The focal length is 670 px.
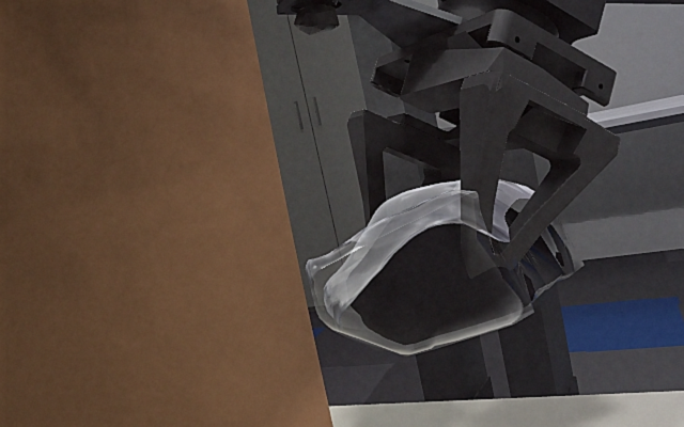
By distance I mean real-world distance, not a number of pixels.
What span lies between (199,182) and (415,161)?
0.687 ft

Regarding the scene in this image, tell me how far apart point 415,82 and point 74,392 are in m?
0.214

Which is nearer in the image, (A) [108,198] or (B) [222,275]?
(A) [108,198]

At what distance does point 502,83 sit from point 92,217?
0.539ft

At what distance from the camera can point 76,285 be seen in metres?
0.109

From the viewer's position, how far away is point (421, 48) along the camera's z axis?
292 millimetres

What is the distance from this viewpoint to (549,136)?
0.843 feet

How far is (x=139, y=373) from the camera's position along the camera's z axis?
0.395ft

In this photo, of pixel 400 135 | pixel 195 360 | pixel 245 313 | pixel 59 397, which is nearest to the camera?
pixel 59 397

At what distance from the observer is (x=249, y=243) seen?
0.164 m

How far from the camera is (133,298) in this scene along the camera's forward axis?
0.397 feet

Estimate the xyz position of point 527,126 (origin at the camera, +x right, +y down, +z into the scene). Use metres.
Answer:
(0.070, -0.033, 0.252)

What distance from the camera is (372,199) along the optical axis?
0.325 m

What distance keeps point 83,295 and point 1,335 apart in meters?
0.017

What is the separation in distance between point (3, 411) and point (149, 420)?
32 millimetres

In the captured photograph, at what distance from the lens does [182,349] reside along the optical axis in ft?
0.436

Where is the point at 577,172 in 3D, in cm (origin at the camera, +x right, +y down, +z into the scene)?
(9.2, -1.6, 25.9)

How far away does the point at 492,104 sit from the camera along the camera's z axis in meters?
0.237

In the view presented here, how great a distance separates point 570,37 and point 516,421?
7.42 inches

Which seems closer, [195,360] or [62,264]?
[62,264]

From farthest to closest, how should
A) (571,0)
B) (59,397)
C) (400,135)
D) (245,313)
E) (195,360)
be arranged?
(400,135) → (571,0) → (245,313) → (195,360) → (59,397)

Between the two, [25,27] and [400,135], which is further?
[400,135]

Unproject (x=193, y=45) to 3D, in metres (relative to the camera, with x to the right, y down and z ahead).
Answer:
(-0.034, -0.038, 0.152)
